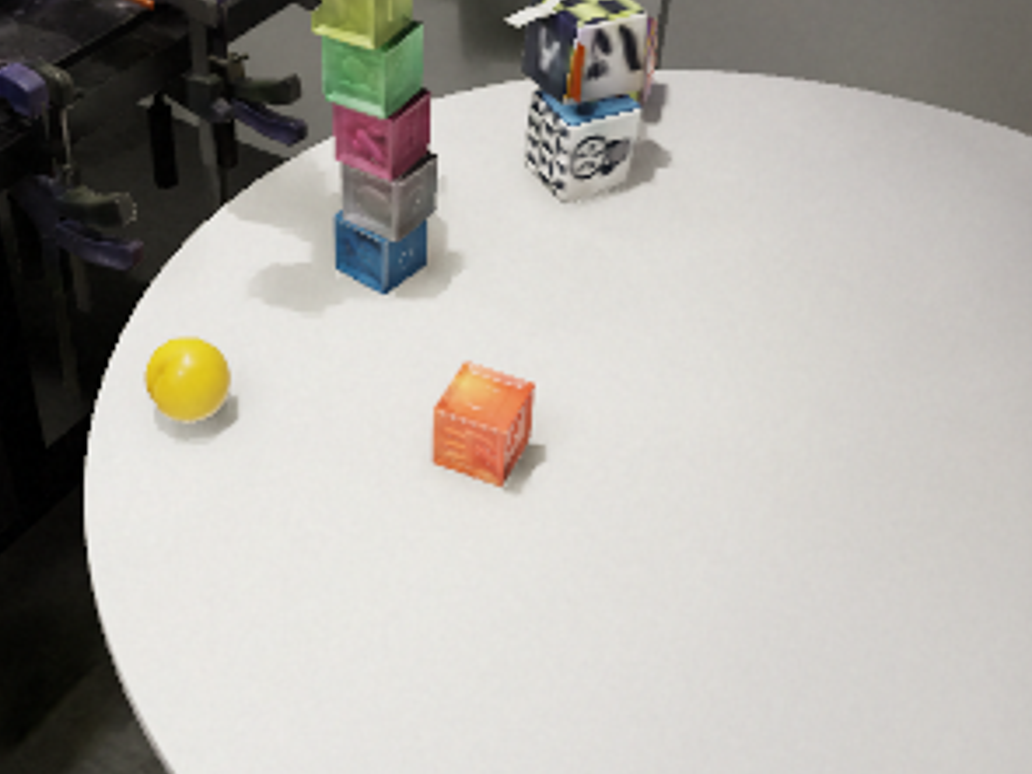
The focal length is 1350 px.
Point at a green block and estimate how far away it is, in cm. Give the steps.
Position in the image: (386, 85)
Endpoints: (322, 70), (422, 70)
Span in pixels = 422 - 322 = 100 px
Actual span ~ 7.4 cm
Distance from the camera = focal length * actual span / span in pixels = 1350 * 7.4 / 100 = 99.9 cm
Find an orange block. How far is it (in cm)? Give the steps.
Position in the image: (502, 415)
Endpoints: (465, 472), (498, 371)
Span in pixels = sqrt((498 - 465)**2 + (472 - 371)**2) = 106 px
Actual span ~ 7.2 cm
Distance from the camera = focal length * actual span / span in pixels = 1350 * 7.2 / 106 = 91.7 cm
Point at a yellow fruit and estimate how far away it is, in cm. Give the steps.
Position in the image: (201, 379)
Endpoints: (157, 348), (218, 409)
Span in pixels = sqrt((218 - 157)**2 + (409 - 348)**2) = 86 px
Actual span ~ 5.9 cm
Distance from the camera = focal length * actual span / span in pixels = 1350 * 5.9 / 86 = 92.6 cm
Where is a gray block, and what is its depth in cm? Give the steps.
Position in the image: (407, 204)
Endpoints: (343, 204), (436, 193)
Span in pixels = sqrt((436 - 343)**2 + (204 - 193)**2) = 94 px
Actual span ~ 7.3 cm
Distance from the camera = focal length * actual span / span in pixels = 1350 * 7.3 / 94 = 104.8 cm
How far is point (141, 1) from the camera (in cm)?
122.4
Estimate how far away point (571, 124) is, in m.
1.128
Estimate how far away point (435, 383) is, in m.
0.995
